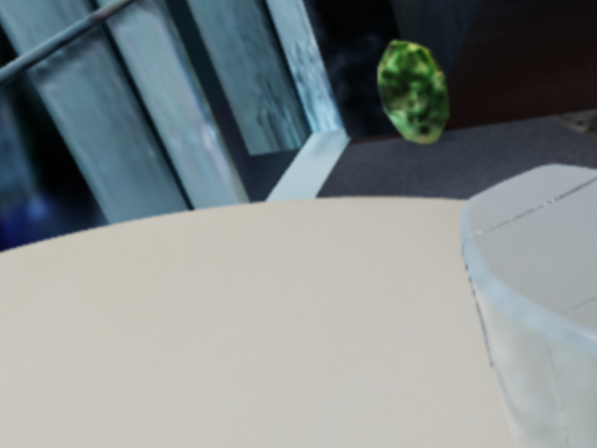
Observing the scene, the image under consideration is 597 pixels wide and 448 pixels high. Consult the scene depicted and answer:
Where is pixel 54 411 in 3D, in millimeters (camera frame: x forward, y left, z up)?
(319, 94, -74)

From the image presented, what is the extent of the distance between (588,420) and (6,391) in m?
0.30

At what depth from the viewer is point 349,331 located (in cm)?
29.4

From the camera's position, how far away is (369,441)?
0.794 ft

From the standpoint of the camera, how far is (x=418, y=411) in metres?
0.24

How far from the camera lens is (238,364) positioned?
0.991 feet

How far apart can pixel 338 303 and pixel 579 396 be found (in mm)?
230

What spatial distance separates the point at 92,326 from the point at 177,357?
6.3 centimetres

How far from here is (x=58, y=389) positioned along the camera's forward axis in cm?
33.1

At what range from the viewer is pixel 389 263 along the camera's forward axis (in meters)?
0.33

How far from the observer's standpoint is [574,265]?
0.09 m

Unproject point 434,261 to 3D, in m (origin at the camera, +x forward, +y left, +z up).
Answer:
(0.314, -0.057, -0.016)

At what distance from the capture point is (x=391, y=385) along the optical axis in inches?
10.24

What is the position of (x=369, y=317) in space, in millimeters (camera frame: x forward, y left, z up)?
(297, -28, -37)

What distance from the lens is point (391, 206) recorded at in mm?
367
